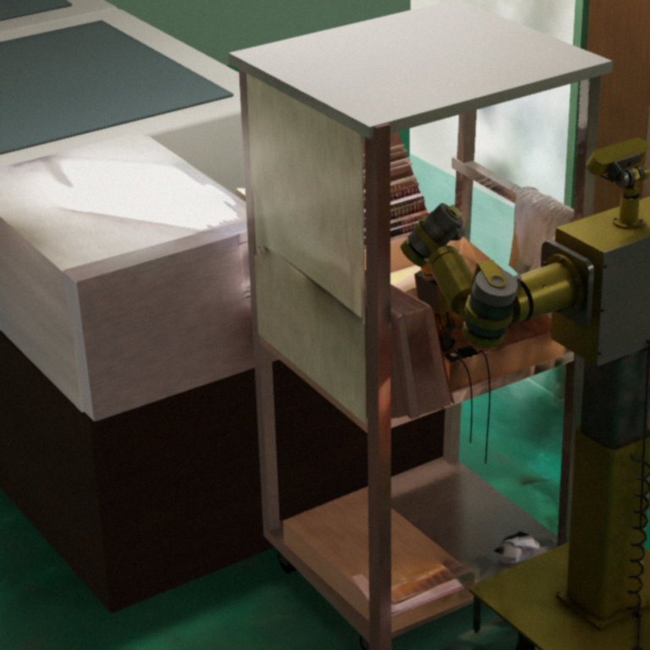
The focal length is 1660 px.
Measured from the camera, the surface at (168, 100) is 5.4 m away.
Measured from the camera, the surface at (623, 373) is 3.9 m away.
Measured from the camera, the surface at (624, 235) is 3.7 m away.
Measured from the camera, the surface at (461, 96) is 3.9 m away.
